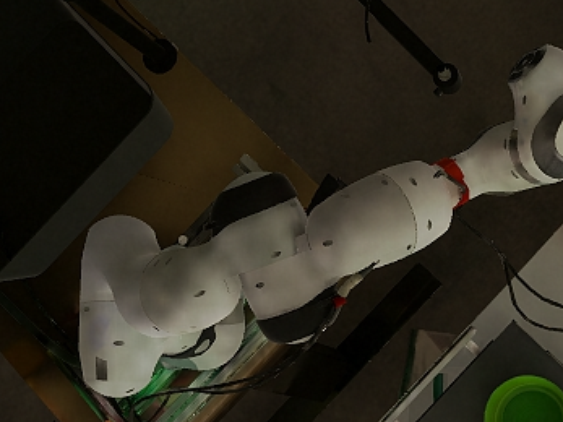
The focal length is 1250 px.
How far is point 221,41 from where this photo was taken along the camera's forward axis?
10.014 feet

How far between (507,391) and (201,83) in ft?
2.772

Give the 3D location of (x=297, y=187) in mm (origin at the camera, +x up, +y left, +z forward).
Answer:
(40, -28, 2147)

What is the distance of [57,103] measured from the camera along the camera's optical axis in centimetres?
231.9

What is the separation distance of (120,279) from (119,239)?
99 mm

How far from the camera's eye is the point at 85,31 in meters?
2.329

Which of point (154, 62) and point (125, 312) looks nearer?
point (125, 312)

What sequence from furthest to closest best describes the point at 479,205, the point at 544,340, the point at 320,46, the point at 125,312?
the point at 320,46 > the point at 479,205 > the point at 544,340 > the point at 125,312

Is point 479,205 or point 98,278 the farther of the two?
point 479,205

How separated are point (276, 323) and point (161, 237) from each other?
0.726m

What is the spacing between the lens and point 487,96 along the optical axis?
110.47 inches

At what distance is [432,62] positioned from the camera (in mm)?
1603

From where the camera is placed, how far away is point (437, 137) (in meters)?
2.825

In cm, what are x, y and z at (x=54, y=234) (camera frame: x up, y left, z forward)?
(-4.1, 39.1, 216.3)

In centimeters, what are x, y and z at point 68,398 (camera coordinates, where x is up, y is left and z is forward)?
(-33.0, 37.4, 220.4)

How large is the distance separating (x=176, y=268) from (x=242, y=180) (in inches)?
5.30

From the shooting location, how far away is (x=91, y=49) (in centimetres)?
231.8

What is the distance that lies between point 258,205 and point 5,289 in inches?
36.40

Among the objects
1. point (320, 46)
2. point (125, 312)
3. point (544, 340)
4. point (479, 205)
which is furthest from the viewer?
point (320, 46)

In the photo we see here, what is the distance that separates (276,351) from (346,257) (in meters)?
0.709

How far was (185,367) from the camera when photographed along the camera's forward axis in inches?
81.66

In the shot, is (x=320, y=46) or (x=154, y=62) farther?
(x=320, y=46)

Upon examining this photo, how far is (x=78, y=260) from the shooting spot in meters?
2.248
